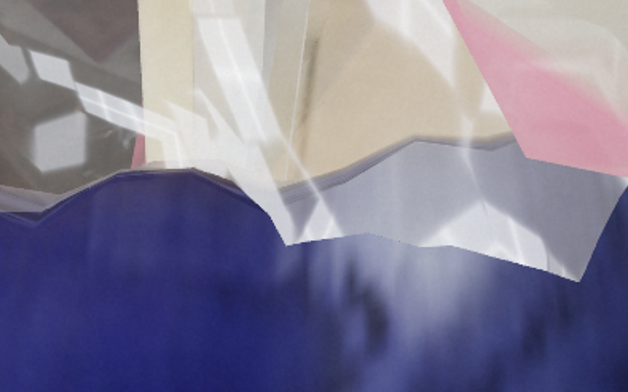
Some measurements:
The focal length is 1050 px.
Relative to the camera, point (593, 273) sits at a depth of 97 mm.
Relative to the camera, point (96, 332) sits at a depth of 97 mm.
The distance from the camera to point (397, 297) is 99 mm.
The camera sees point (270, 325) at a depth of 96 mm.
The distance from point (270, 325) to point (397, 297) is 12 mm.
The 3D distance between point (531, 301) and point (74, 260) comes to 43 mm.
